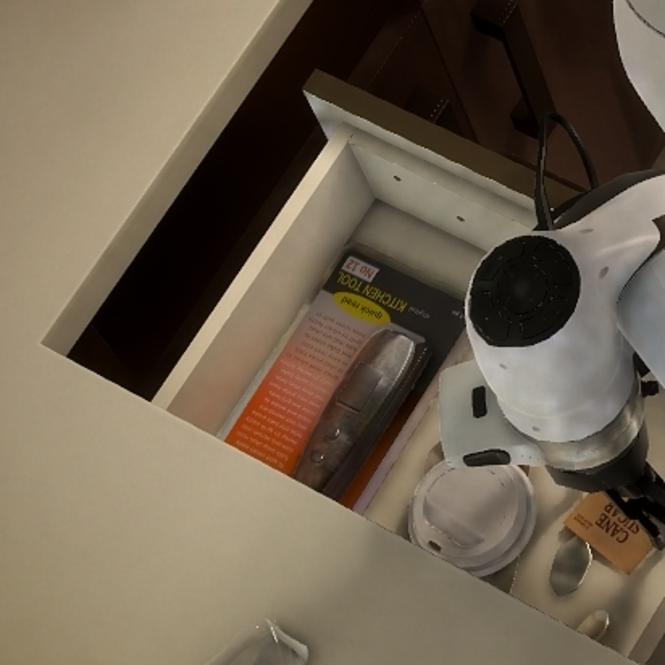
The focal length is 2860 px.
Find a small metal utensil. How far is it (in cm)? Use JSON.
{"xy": [567, 568], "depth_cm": 197.5}
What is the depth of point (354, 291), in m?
2.089
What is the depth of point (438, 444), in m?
2.028
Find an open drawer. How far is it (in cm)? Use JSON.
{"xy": [428, 186], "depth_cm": 203.4}
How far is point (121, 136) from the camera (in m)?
2.003
